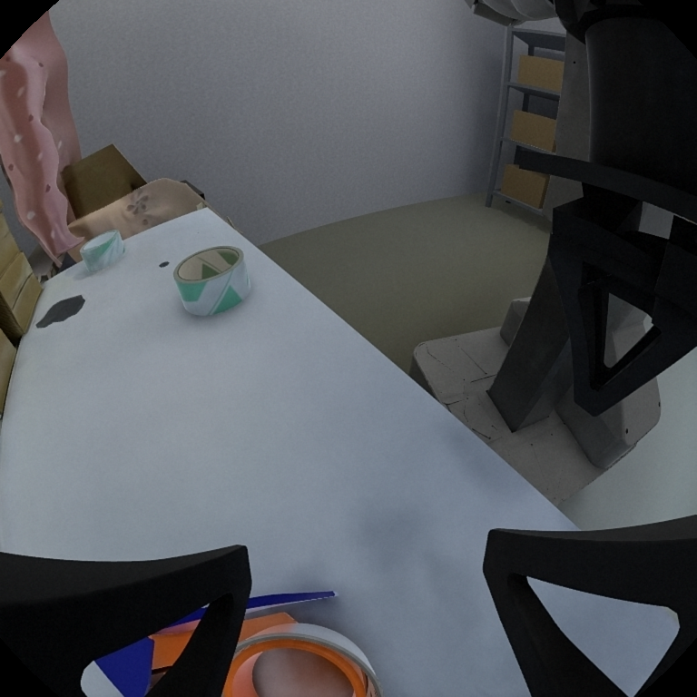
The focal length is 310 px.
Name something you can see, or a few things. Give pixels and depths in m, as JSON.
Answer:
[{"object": "carton", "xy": [95, 191], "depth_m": 0.630}, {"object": "green striped tape roll", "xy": [199, 276], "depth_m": 0.379}]

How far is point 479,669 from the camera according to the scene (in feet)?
0.344

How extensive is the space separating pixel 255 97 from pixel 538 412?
1762mm

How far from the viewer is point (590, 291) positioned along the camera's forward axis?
9.5 cm

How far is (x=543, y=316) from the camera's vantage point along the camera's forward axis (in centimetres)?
45.5

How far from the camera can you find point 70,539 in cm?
14.7

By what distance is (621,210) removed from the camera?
8.3cm

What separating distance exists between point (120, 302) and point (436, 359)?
67.0 centimetres

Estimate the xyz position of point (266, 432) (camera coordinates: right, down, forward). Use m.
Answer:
(-0.065, 0.067, 0.236)

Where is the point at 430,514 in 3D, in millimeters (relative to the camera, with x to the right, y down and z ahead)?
(56, 113, 188)

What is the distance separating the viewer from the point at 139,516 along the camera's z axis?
17.5cm

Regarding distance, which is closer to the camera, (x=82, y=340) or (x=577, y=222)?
(x=577, y=222)

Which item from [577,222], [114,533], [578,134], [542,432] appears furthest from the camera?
[542,432]

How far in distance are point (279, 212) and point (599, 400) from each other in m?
1.873

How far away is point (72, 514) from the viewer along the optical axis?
0.163 meters

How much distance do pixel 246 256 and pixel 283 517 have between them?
14.94 inches

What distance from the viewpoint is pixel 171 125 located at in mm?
1033

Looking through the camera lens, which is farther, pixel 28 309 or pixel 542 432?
pixel 542 432
